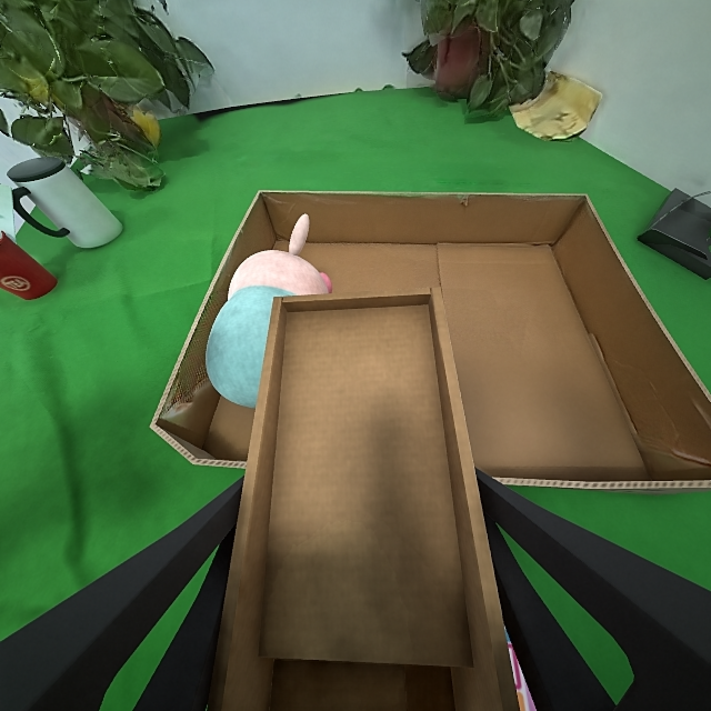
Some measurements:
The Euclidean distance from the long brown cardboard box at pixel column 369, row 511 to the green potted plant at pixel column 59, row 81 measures 86.6 centimeters.
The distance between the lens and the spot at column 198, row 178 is 55.9 centimeters.
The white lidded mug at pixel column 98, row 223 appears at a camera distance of 43.1 centimeters.
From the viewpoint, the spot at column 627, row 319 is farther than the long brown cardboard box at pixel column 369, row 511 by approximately 16.7 centimeters.
